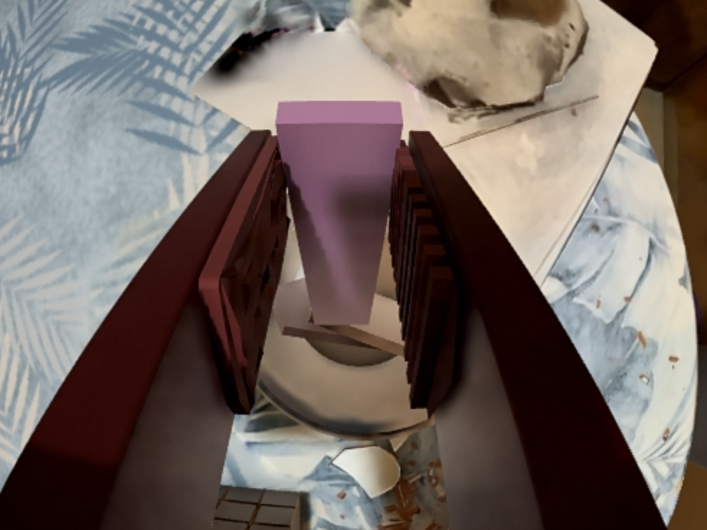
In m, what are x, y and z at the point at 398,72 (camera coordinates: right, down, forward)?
(0.033, -0.138, 0.290)

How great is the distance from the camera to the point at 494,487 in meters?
0.028

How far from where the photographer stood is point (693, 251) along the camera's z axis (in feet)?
2.828

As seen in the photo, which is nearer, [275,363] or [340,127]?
[340,127]

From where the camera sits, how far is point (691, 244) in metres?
0.872

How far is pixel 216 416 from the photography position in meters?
0.042

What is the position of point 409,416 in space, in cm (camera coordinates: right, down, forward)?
(2.4, 6.4, 17.3)

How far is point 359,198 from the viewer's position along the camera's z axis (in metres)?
0.082

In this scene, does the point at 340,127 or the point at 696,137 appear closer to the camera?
the point at 340,127

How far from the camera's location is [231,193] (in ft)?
0.168

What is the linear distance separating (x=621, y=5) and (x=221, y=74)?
1.041 meters

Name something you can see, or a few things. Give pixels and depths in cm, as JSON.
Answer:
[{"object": "purple rectangular block", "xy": [352, 138], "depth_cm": 6.6}, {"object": "white tile shard", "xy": [360, 464], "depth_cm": 26.9}]

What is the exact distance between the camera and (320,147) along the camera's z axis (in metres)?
0.068

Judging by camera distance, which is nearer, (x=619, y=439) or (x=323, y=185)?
(x=619, y=439)

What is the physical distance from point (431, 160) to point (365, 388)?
0.584ft

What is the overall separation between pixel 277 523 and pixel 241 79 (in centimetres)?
30.1

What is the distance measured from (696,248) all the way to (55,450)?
121.4 cm

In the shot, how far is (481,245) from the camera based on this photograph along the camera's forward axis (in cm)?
4.2
